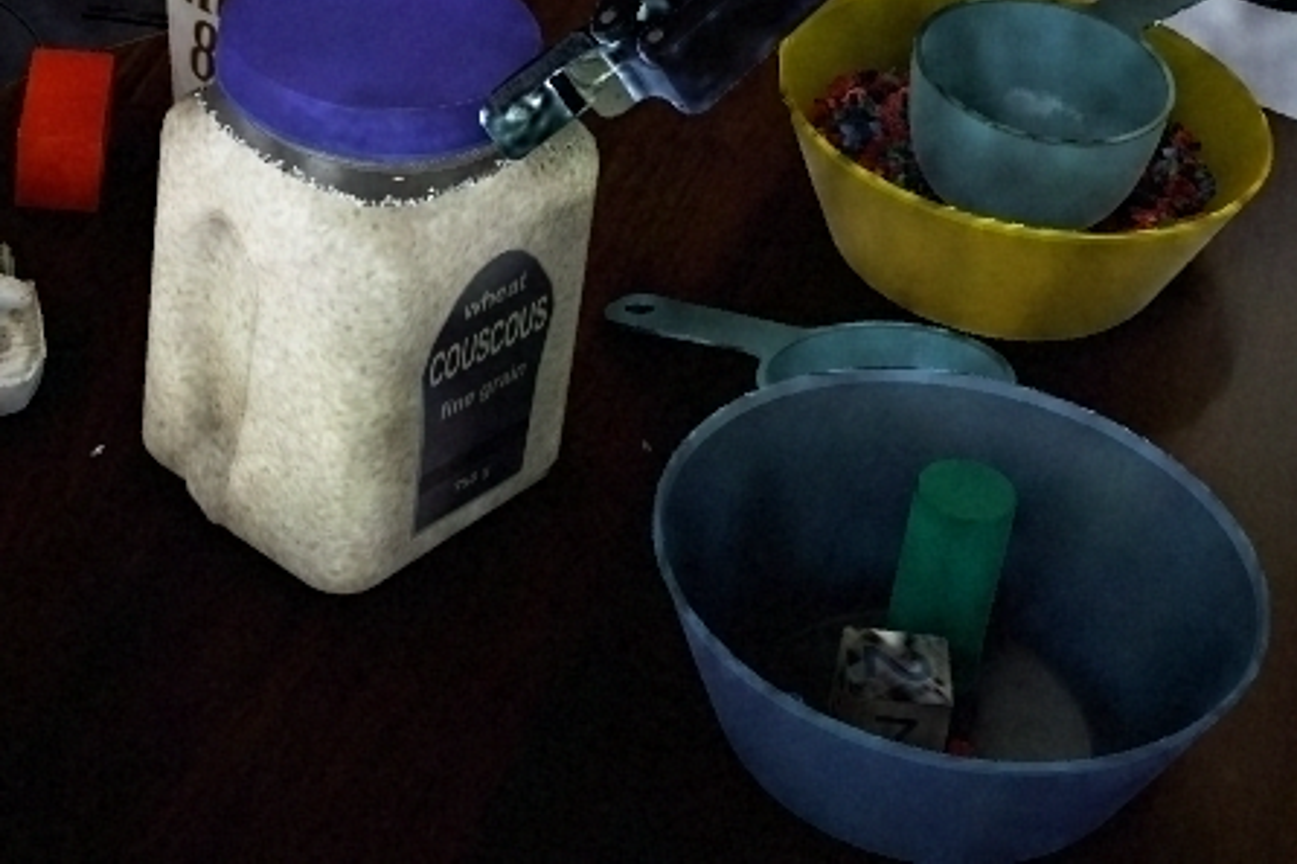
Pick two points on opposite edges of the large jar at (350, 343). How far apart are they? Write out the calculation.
True size ≈ 12.7 cm
Edges: (148, 319), (569, 370)
Size in pixels = √((569 - 148)² + (370 - 319)²) = 424 px
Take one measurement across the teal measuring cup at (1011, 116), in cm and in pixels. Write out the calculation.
True size ≈ 9.3 cm
Edges: (910, 134), (1174, 88)
Size in pixels = √((1174 - 910)² + (134 - 88)²) = 268 px
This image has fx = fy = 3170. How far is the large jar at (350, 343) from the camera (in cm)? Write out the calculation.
Depth = focal length × true size / size in pixels = 3170 × 12.7 / 424 = 95.0 cm
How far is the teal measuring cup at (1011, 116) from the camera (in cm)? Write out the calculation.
Depth = focal length × true size / size in pixels = 3170 × 9.3 / 268 = 110.0 cm
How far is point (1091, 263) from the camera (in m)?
1.045
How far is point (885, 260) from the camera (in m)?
1.075
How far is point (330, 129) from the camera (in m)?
0.866
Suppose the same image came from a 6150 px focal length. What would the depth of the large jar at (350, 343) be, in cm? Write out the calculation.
Depth = focal length × true size / size in pixels = 6150 × 12.7 / 424 = 184.2 cm
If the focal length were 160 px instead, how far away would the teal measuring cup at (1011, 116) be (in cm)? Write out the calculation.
Depth = focal length × true size / size in pixels = 160 × 9.3 / 268 = 5.6 cm
